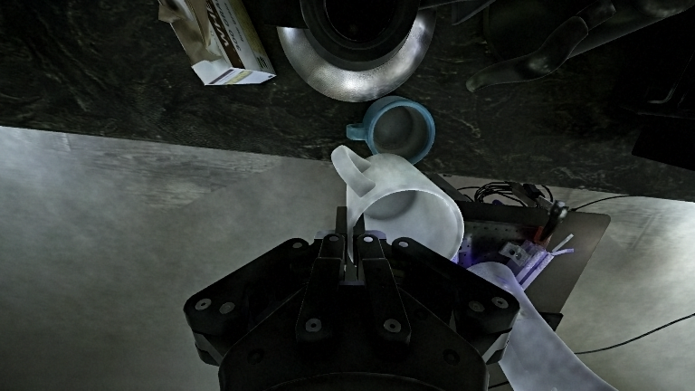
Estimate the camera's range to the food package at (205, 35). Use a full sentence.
The food package at (205, 35) has a depth from the camera of 195mm.
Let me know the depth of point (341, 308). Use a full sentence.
Seen from the camera, point (341, 308) lies at a depth of 98mm.
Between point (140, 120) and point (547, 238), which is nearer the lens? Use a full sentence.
Comparing point (547, 238) with point (140, 120), the nearer to the camera is point (140, 120).
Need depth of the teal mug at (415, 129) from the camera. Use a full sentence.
Along the camera's viewing axis, the teal mug at (415, 129) is 373mm out.
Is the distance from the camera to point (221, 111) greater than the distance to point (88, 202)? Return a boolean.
false
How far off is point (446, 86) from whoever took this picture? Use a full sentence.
The photo places point (446, 86) at a depth of 380mm.
